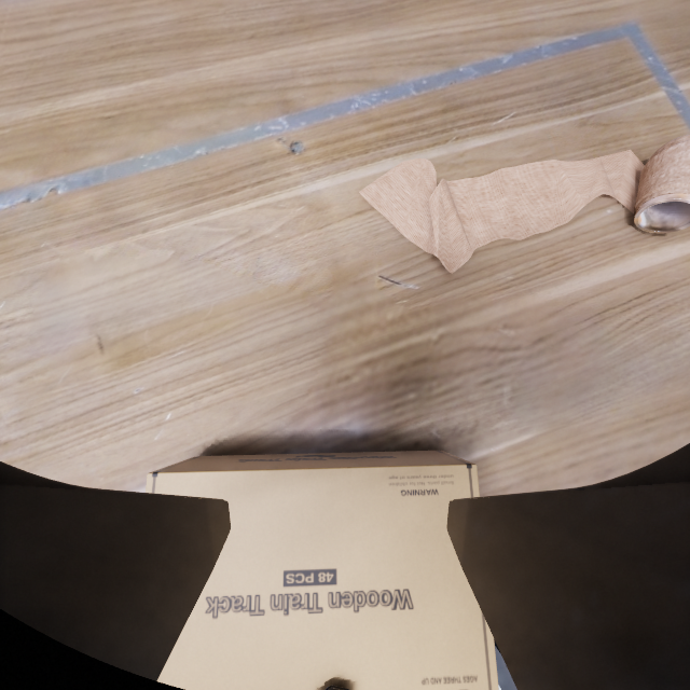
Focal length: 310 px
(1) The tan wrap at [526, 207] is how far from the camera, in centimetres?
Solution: The tan wrap at [526, 207] sits 30.1 cm from the camera.
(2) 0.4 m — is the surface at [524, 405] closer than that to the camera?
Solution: yes
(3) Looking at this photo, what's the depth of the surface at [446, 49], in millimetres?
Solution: From where the picture was taken, the surface at [446, 49] is about 340 mm away.
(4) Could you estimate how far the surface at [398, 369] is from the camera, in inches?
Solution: From the viewpoint of this photo, the surface at [398, 369] is 10.5 in away.
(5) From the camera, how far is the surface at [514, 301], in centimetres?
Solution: Measured from the camera, the surface at [514, 301] is 28.3 cm away.
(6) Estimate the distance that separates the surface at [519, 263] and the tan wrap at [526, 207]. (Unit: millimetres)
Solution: Going straight from the surface at [519, 263] to the tan wrap at [526, 207] covers 60 mm.
